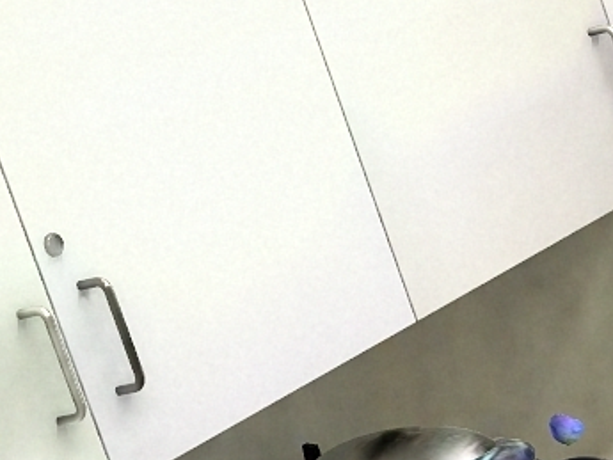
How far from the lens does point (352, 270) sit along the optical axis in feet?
12.625

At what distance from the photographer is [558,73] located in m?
4.137

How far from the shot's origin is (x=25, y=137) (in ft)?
11.669

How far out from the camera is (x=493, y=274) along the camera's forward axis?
13.134 feet

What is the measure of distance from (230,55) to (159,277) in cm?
25.0

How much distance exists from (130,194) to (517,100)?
1.927 ft

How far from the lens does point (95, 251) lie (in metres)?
3.596

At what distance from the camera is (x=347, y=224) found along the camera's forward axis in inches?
151.73

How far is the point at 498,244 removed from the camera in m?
4.018

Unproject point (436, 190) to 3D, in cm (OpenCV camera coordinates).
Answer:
(12.9, -3.9, 396.0)

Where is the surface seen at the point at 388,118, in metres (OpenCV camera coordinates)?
(0.081, -0.111, 3.926)

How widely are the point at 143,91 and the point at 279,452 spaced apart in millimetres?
654

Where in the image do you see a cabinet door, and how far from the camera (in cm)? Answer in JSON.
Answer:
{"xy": [132, 59], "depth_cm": 367.4}

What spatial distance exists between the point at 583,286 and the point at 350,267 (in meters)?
0.835

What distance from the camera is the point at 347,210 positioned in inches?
151.87
